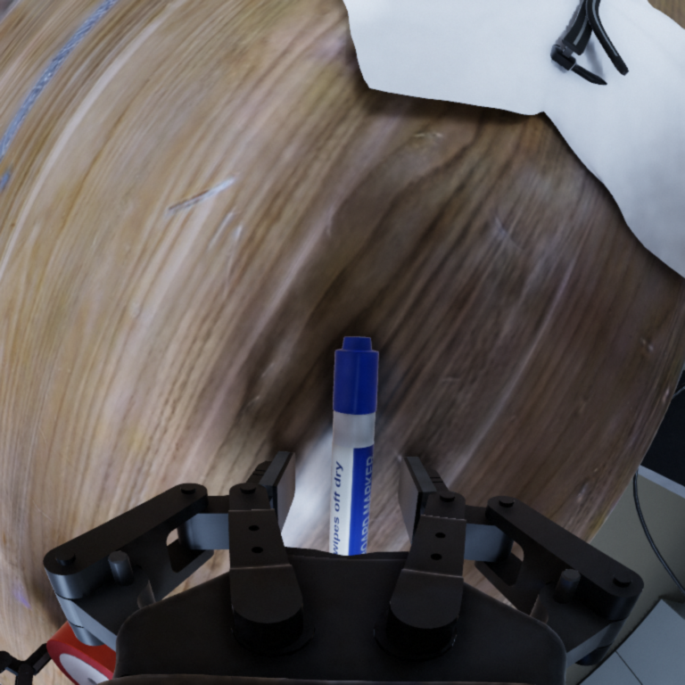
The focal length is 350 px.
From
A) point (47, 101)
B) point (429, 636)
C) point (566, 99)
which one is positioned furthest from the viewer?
point (47, 101)

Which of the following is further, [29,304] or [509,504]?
[29,304]

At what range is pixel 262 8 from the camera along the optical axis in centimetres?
13.9

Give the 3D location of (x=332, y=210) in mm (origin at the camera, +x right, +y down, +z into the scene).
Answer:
(-4, -56, 143)

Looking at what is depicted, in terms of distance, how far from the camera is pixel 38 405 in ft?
0.49

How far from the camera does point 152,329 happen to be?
147mm

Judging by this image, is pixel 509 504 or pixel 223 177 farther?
pixel 223 177

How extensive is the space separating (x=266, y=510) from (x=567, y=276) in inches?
6.23

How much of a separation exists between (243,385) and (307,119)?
12.5 cm

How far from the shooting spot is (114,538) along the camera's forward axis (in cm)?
6.4

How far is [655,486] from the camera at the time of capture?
1009 mm

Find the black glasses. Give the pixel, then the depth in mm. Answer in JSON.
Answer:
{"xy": [581, 33], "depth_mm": 95}

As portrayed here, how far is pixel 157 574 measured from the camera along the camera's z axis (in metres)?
0.07

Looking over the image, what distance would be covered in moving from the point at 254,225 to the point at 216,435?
9.5cm

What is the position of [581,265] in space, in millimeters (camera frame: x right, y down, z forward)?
(116, -37, 142)

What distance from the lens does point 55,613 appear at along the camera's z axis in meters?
0.16

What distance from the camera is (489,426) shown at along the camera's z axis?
0.477 ft

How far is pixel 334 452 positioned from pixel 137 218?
0.14 metres
